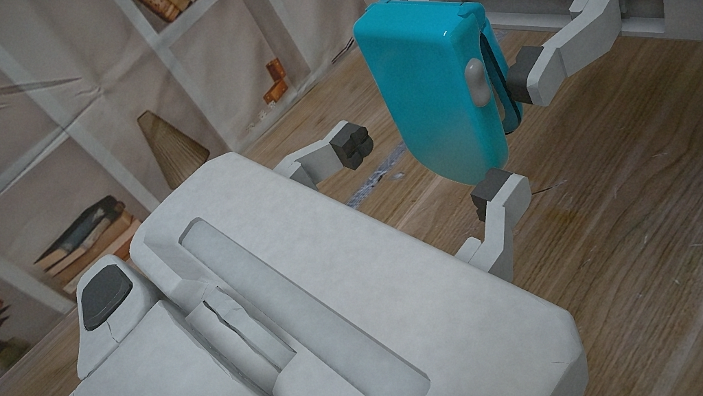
Question: Can you tell me which is farther away, pixel (605,386) or the blue rounded box @ (425,59)?
Answer: pixel (605,386)

Question: How far is pixel (407,385) located from the blue rounded box @ (425,59)?
Answer: approximately 4.5 inches

Question: Is pixel (498,367) located more distant from the camera compared to pixel (520,269)?
Answer: nope

Question: Pixel (407,385) nearer to the lens than pixel (176,140)?
Answer: yep

